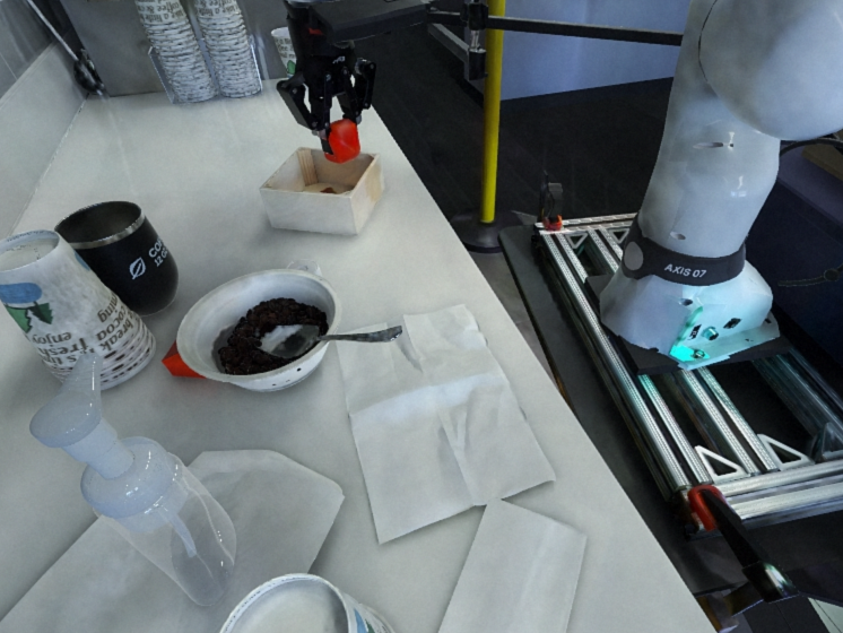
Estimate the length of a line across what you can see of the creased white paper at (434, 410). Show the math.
Actual size ≈ 16.0 cm
Endpoints: (354, 440), (510, 384)
Size in the image = √((510 − 354)² + (440 − 384)²) = 166 px
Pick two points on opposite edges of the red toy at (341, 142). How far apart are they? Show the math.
Actual size ≈ 5.8 cm
Endpoints: (341, 118), (341, 163)
Size in the image = 163 − 118 = 45 px
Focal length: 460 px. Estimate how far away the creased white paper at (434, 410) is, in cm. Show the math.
Depth = focal length × actual size / size in the image = 460 × 16.0 / 166 = 44.3 cm
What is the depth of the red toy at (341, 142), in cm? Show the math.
Depth = focal length × actual size / size in the image = 460 × 5.8 / 45 = 59.3 cm
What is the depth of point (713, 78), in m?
0.359
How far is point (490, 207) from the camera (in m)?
2.056
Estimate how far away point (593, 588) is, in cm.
33.6
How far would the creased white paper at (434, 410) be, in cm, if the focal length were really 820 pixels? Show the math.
Depth = focal length × actual size / size in the image = 820 × 16.0 / 166 = 79.0 cm
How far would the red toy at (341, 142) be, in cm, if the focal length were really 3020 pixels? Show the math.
Depth = focal length × actual size / size in the image = 3020 × 5.8 / 45 = 389.2 cm
